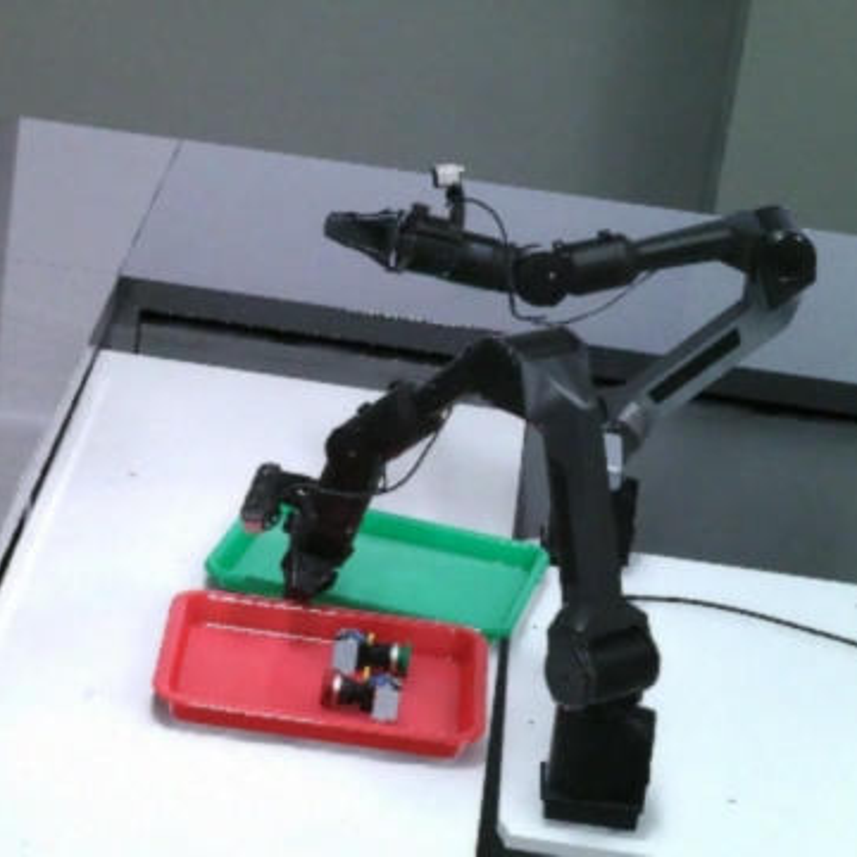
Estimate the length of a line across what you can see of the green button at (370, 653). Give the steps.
Actual span ≈ 7.4 cm
Edge pixels: (333, 649), (409, 658)
Span in the image = √((409 − 333)² + (658 − 649)²) = 77 px
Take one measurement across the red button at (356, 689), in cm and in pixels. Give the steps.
Actual span ≈ 7.6 cm
Edge pixels: (322, 680), (399, 701)
Span in the image = √((399 − 322)² + (701 − 680)²) = 80 px
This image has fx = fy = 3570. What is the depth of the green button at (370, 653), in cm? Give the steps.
Depth = focal length × actual span ÷ span in the image = 3570 × 7.4 ÷ 77 = 343.1 cm
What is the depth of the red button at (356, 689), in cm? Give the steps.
Depth = focal length × actual span ÷ span in the image = 3570 × 7.6 ÷ 80 = 339.1 cm
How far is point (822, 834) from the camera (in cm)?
330.8
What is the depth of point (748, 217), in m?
3.718
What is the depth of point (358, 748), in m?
3.359
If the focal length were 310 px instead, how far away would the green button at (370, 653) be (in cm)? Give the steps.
Depth = focal length × actual span ÷ span in the image = 310 × 7.4 ÷ 77 = 29.8 cm
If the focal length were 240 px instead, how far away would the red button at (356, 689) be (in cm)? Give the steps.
Depth = focal length × actual span ÷ span in the image = 240 × 7.6 ÷ 80 = 22.8 cm
